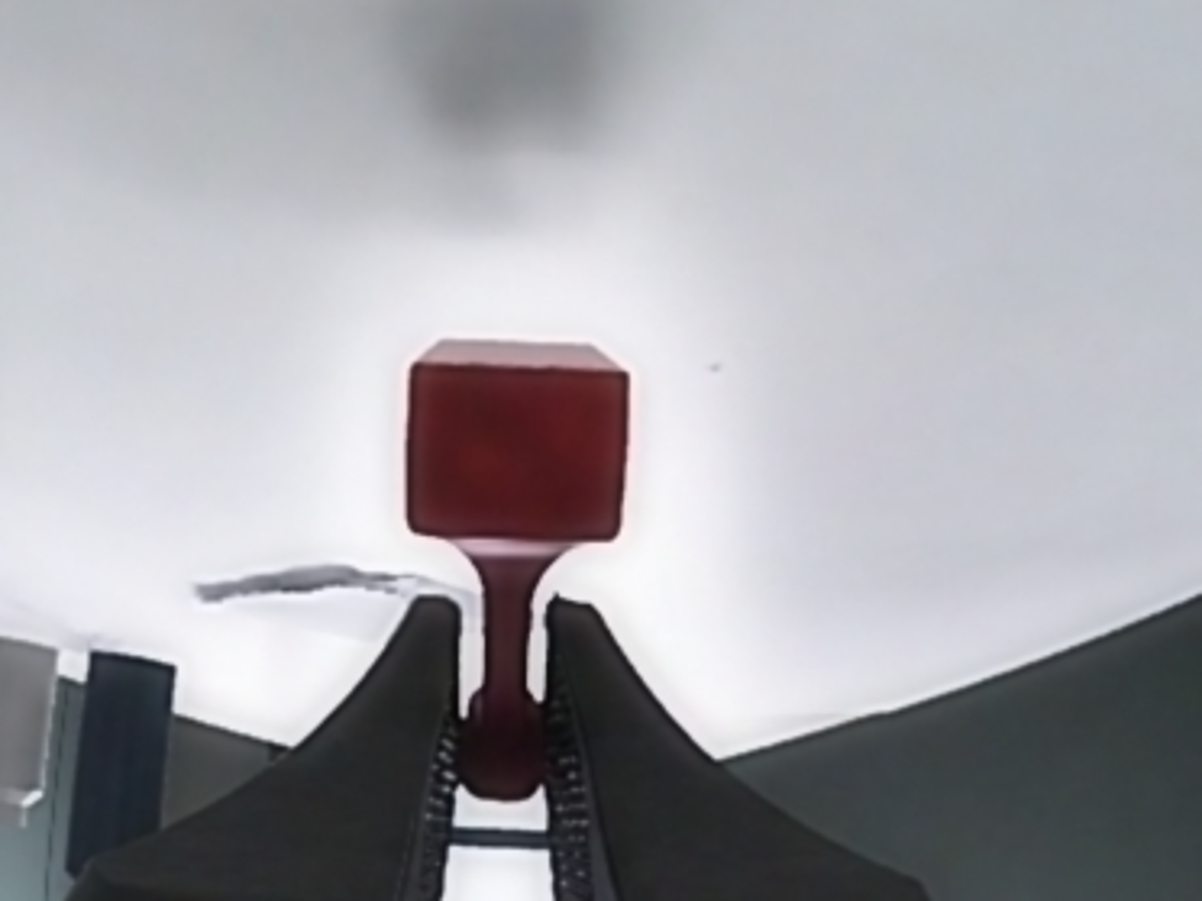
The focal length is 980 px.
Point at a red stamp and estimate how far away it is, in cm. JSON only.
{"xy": [550, 414], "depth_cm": 9.1}
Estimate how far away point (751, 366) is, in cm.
16.7
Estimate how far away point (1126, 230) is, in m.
0.12
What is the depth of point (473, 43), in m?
0.10
